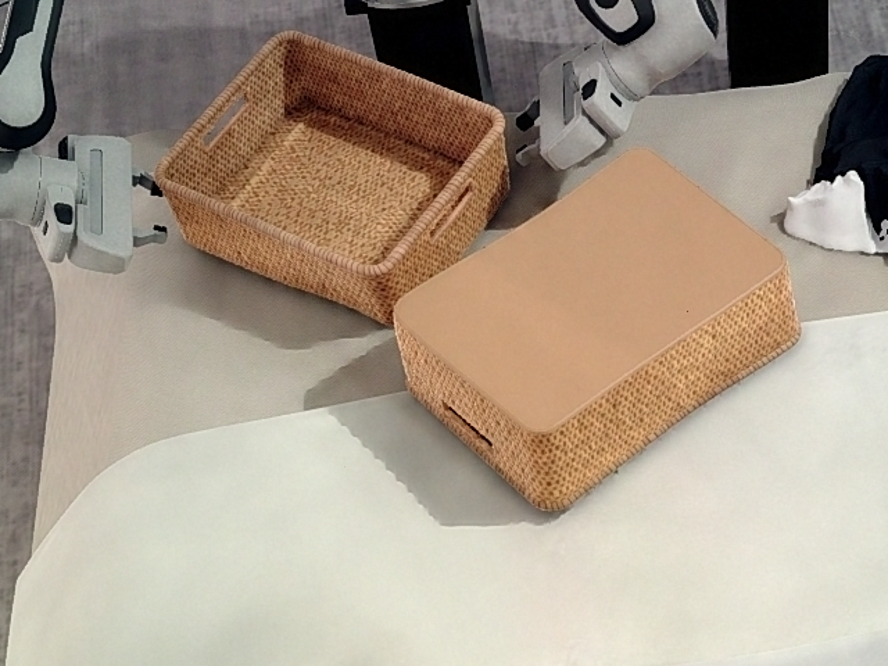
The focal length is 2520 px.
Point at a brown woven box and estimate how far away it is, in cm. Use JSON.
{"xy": [569, 371], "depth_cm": 279.5}
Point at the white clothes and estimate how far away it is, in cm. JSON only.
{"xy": [851, 226], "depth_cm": 303.2}
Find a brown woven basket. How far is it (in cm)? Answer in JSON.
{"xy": [299, 158], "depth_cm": 325.4}
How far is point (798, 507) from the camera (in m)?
2.807
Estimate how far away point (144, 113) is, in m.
3.975
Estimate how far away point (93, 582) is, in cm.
292.9
